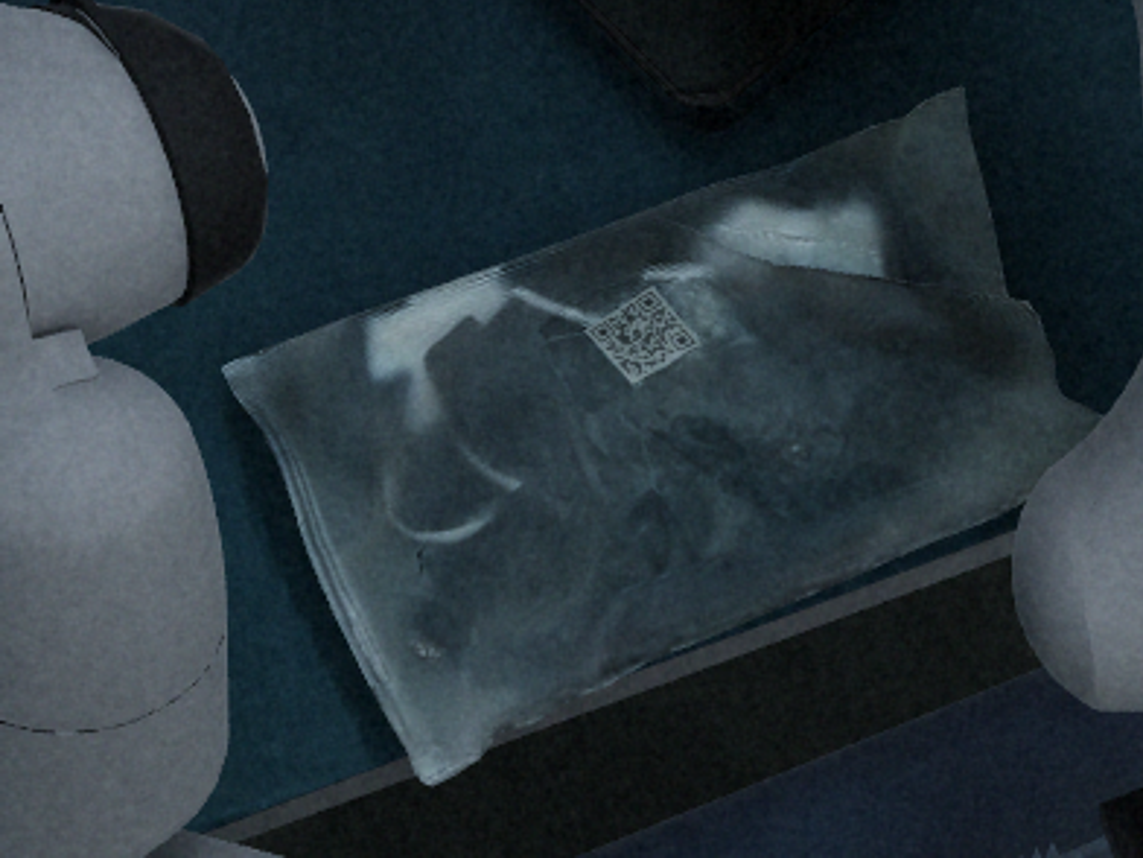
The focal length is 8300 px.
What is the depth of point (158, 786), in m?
2.94
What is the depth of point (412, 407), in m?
3.52
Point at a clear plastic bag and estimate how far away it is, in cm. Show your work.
Pixel: (599, 386)
Edge pixels: (318, 580), (1000, 265)
Size in the image = sqrt((1000 - 318)**2 + (580 - 265)**2) = 751 px
Actual size ~ 32.5 cm
Distance from the camera = focal length * actual size / size in the image = 8300 * 32.5 / 751 = 359.2 cm
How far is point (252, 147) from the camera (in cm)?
290.1
